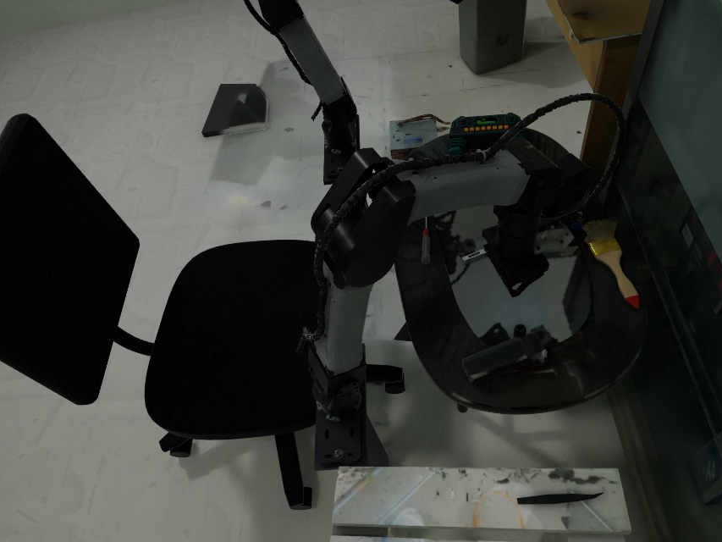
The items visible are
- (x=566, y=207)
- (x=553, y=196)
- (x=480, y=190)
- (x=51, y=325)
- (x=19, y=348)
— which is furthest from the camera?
(x=51, y=325)

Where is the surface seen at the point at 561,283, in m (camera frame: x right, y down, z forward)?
(0.363, 0.022, 0.954)

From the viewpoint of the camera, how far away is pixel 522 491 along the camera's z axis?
64.7 cm

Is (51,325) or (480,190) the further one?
(51,325)

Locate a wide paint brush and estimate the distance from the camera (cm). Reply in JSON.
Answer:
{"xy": [611, 256], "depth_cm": 94.8}

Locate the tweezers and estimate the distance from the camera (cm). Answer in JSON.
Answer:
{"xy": [576, 496], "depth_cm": 62.9}

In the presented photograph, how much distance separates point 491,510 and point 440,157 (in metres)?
0.42

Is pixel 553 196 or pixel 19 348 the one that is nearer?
pixel 553 196

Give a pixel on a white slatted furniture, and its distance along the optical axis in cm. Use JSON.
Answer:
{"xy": [448, 503], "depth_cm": 65.5}

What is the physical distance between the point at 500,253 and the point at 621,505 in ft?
1.18

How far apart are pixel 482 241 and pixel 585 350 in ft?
0.93

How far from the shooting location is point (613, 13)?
2.971ft

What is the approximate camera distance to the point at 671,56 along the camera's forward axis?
2.490 feet

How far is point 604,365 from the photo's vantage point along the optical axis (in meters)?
0.85

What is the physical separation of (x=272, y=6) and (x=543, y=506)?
0.87 m

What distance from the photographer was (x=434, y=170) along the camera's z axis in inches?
22.82

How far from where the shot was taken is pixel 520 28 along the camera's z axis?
6.130 feet

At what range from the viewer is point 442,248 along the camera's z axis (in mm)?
1045

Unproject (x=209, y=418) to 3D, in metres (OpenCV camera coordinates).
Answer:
(-0.297, 0.290, 1.043)

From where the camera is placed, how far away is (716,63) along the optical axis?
2.132ft
